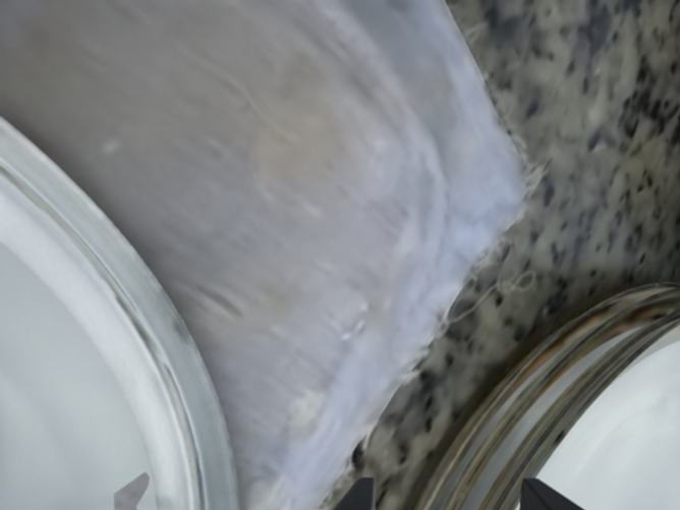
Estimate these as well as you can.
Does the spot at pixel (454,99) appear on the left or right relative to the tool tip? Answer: right
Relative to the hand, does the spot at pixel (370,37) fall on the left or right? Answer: left
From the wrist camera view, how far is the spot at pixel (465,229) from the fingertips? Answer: 6.0 in
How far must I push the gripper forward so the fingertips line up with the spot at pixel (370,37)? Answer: 4.8 in
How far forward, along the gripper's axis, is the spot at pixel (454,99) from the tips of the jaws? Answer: 5.7 in
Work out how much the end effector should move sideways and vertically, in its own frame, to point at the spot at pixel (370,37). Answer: left: 0.7 in, up: 3.5 in
